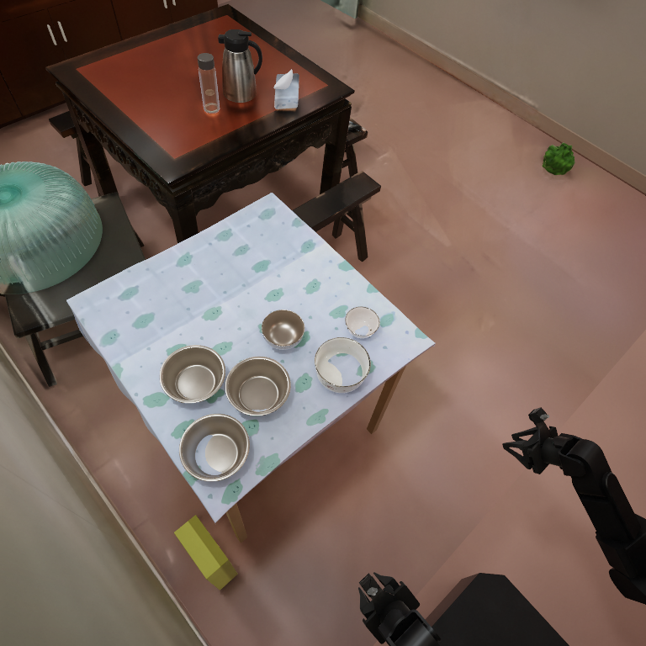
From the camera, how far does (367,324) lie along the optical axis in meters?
1.60

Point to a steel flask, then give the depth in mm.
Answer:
[235,69], 2023 mm

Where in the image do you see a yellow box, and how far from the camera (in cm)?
(198, 548), 159.4 cm

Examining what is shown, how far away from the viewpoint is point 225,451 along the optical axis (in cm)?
135.3

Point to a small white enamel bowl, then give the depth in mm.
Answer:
(357, 315), 1597 mm

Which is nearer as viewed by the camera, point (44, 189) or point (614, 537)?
point (614, 537)

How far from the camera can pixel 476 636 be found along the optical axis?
1.64m

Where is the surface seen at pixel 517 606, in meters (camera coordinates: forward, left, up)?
(1.699, -0.657, -0.955)

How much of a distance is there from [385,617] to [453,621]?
3.087 ft

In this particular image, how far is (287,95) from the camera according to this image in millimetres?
2102

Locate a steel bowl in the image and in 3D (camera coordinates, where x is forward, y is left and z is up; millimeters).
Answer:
[200,379], at (1459, 355, -165)

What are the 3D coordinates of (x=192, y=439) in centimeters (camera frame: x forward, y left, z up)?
(133.3, 34.6, -30.9)

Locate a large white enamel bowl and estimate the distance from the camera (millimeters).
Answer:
(325, 352), 1514 millimeters

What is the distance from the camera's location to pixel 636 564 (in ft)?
3.44

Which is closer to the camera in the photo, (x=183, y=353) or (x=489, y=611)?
(x=183, y=353)

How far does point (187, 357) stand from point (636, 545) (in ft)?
3.88

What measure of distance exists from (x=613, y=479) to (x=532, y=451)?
16.2 centimetres

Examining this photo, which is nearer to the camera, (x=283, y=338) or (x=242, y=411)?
(x=242, y=411)

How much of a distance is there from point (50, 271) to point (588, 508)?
6.576ft

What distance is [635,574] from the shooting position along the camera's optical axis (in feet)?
3.47

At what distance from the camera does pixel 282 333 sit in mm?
1556

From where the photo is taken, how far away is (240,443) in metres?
1.35
